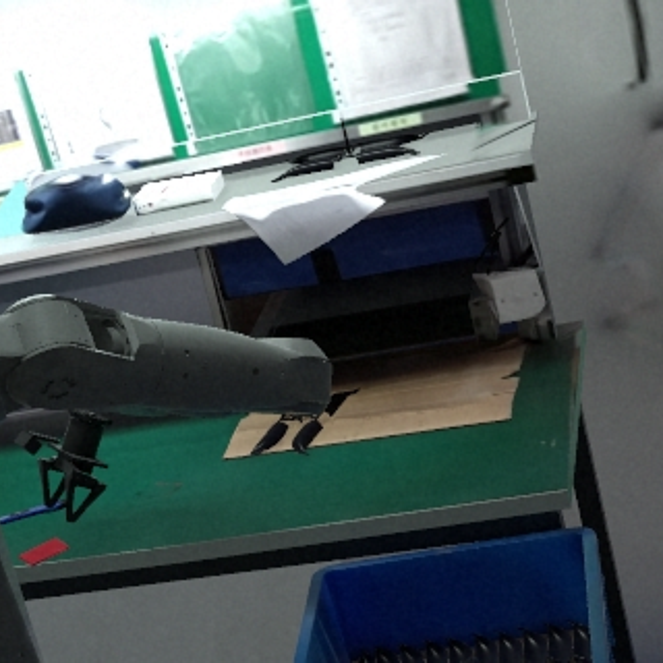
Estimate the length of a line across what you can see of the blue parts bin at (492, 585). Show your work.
Real size ≈ 43.2 cm
Edges: (309, 594), (604, 594)
Size in the image = 604 − 309 = 295 px
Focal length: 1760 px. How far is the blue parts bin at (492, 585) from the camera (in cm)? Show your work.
Distance = focal length × real size / size in the image = 1760 × 43.2 / 295 = 257.7 cm
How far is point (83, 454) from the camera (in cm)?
277.5
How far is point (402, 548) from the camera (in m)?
2.635
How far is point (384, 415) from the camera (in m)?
2.953
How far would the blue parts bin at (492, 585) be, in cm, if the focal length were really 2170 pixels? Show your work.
Distance = focal length × real size / size in the image = 2170 × 43.2 / 295 = 317.8 cm
